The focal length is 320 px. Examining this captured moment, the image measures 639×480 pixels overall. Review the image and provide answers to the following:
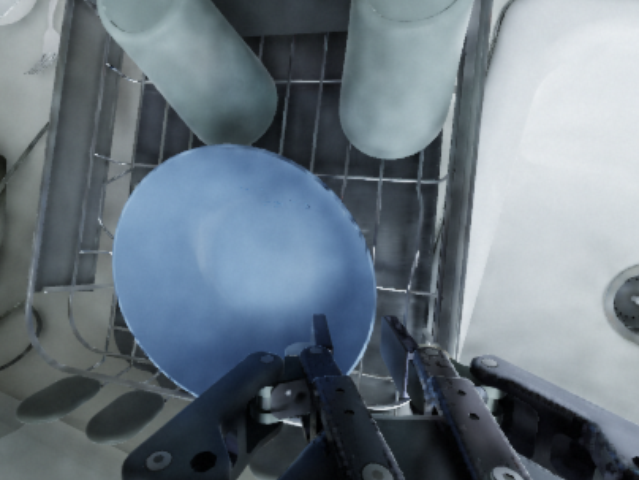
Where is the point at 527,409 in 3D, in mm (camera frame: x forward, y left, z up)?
(111, -67, -56)

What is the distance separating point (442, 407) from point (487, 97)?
0.307 metres

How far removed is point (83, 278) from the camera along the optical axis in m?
0.290

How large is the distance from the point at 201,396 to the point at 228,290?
175mm

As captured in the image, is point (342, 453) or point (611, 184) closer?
point (342, 453)

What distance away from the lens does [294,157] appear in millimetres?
316

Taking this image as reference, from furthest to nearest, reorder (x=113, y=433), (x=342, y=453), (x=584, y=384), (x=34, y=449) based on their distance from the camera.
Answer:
(x=584, y=384) > (x=34, y=449) > (x=113, y=433) > (x=342, y=453)

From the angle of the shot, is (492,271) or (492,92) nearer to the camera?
(492,92)

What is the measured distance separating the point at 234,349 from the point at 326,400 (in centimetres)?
18.0

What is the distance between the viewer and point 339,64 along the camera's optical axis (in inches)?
12.42

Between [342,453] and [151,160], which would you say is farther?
[151,160]

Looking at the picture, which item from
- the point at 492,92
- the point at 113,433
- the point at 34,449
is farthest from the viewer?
the point at 34,449

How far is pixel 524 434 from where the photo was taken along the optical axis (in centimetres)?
11.2

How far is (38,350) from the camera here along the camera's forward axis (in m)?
0.233

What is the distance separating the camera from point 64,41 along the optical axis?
0.819 feet

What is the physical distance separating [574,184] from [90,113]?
597mm

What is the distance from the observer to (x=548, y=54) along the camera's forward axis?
0.303 m

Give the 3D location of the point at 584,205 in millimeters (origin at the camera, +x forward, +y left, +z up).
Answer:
(479, -361, 47)

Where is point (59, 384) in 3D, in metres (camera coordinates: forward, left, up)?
(0.248, 0.215, -0.118)

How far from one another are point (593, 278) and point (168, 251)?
21.35 inches

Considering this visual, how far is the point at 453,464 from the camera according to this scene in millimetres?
75

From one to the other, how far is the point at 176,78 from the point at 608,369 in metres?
0.606

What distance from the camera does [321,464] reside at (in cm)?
7.3
